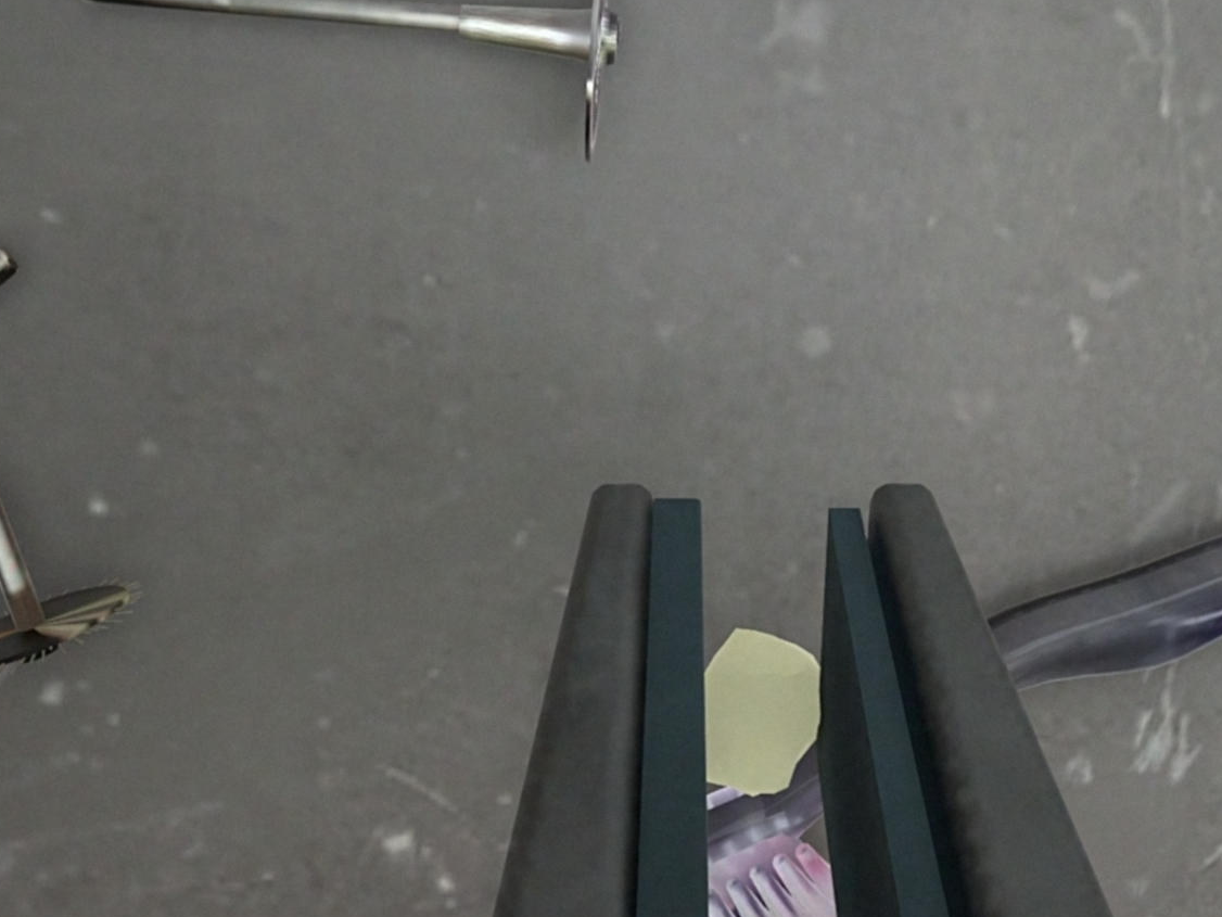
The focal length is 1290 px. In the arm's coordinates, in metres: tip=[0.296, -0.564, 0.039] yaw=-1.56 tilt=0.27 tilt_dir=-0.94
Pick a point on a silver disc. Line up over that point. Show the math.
Silver disc: at (512, 30)
Spot straight below the gripper: (626, 388)
Error right in the image ≈ -0.012 m
Error up in the image ≈ 0.037 m
Image right, in the arm's axes = (cos(yaw), sin(yaw)) = (cos(-1.56), sin(-1.56)) = (0.011, -1.000)
Image up, in the arm's axes = (-sin(yaw), cos(yaw)) = (1.000, 0.011)
Move = error right · image right + error up · image up = -0.012 · (0.011, -1.000) + 0.037 · (1.000, 0.011) = (0.037, 0.012) m
Target = tip + move = (0.296, -0.564) + (0.037, 0.012) = (0.333, -0.552) m
Length of the move = √(0.037² + 0.012²) = 0.039 m
Already lined up (within 0.02 m)? 0.039 ≥ 0.02, so no
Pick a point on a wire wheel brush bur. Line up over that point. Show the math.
Wire wheel brush bur: at (79, 608)
Spot straight below the gripper: (626, 388)
Error right in the image ≈ -0.052 m
Error up in the image ≈ -0.014 m
Image right, in the arm's axes = (cos(yaw), sin(yaw)) = (cos(-1.56), sin(-1.56)) = (0.011, -1.000)
Image up, in the arm's axes = (-sin(yaw), cos(yaw)) = (1.000, 0.011)
Move = error right · image right + error up · image up = -0.052 · (0.011, -1.000) + (-0.014) · (1.000, 0.011) = (-0.015, 0.052) m
Target = tip + move = (0.296, -0.564) + (-0.015, 0.052) = (0.281, -0.512) m
Length of the move = √((-0.015)² + 0.052²) = 0.054 m
Already lined up (within 0.02 m)? 0.054 ≥ 0.02, so no
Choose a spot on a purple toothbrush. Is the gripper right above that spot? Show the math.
Purple toothbrush: at (1138, 609)
Spot straight below the gripper: (626, 388)
Error right in the image ≈ 0.056 m
Error up in the image ≈ -0.027 m
Image right, in the arm's axes = (cos(yaw), sin(yaw)) = (cos(-1.56), sin(-1.56)) = (0.011, -1.000)
Image up, in the arm's axes = (-sin(yaw), cos(yaw)) = (1.000, 0.011)
Move = error right · image right + error up · image up = 0.056 · (0.011, -1.000) + (-0.027) · (1.000, 0.011) = (-0.026, -0.056) m
Target = tip + move = (0.296, -0.564) + (-0.026, -0.056) = (0.270, -0.620) m
Length of the move = √((-0.026)² + (-0.056)²) = 0.062 m
Lined up (within 0.02 m)? 0.062 ≥ 0.02, so no
